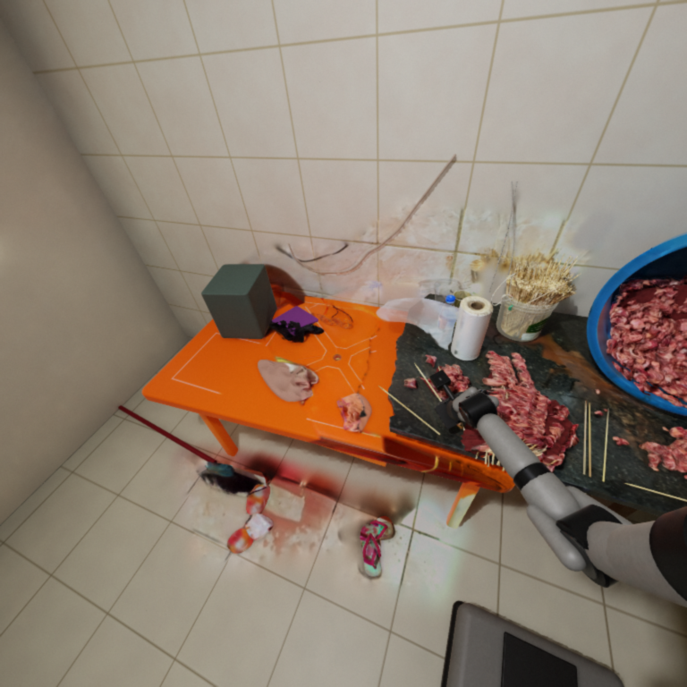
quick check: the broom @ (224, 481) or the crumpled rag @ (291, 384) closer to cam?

the crumpled rag

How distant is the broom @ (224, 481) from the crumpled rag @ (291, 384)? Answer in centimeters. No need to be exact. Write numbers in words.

eighty-one centimetres

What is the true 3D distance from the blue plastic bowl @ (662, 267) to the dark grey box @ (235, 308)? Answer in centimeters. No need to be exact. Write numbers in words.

one hundred forty-two centimetres

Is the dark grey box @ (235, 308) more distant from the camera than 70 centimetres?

yes

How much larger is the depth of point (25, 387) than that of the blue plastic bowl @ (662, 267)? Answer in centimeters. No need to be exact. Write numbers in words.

sixty-three centimetres

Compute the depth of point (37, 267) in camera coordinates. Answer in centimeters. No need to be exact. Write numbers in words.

one hundred fifty-one centimetres

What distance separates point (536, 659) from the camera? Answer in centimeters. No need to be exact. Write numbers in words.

ninety-seven centimetres

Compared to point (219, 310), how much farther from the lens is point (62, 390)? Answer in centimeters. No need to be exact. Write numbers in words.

forty-one centimetres

